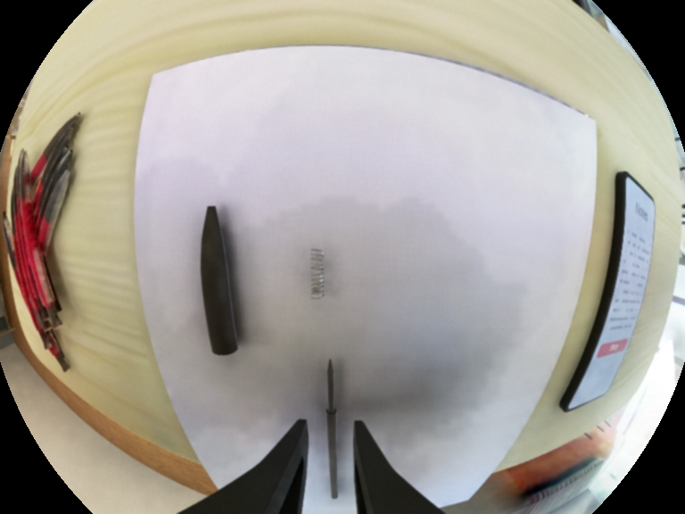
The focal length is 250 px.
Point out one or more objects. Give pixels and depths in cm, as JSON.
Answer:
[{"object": "black phone", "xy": [597, 366], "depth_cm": 8.6}, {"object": "thin dark ink refill", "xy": [334, 492], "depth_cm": 9.8}]

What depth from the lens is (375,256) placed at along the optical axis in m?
0.082

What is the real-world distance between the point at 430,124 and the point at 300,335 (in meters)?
0.089

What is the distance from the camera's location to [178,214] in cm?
7.9

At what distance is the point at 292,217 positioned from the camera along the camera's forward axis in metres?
0.080

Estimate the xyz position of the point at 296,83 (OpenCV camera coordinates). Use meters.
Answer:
(-0.017, -0.062, 0.072)

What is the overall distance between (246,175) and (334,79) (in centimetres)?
4.7

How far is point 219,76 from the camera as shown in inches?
2.80

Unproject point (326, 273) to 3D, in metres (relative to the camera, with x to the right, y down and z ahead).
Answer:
(-0.005, 0.006, 0.083)

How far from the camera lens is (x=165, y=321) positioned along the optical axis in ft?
0.283

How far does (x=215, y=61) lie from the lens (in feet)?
0.229

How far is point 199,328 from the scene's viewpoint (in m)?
0.086

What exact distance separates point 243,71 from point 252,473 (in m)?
0.128

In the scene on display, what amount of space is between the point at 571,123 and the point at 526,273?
0.256 feet

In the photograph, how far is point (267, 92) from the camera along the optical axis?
73 millimetres
